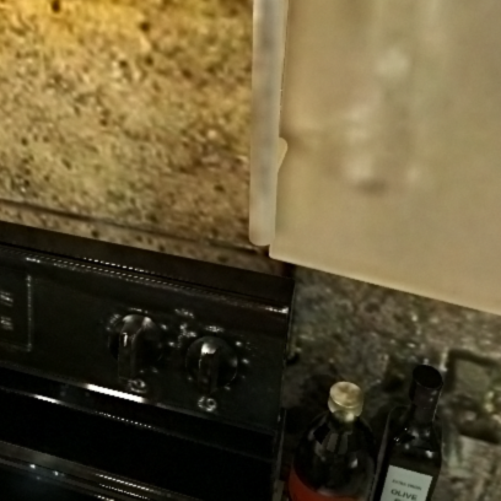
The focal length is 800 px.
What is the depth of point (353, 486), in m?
0.76
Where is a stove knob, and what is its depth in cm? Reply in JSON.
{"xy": [130, 354], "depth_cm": 73.8}
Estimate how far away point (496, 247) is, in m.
0.34
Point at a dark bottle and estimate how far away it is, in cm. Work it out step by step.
Pixel: (328, 473)
Edge pixels: (293, 452), (376, 465)
Apparent span = √((376 - 293)² + (465 - 452)²) = 84 px
Real span ≈ 7.9 cm
Depth = focal length · real span / apparent span = 800 · 7.9 / 84 = 75.2 cm
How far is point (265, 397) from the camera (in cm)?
74.8
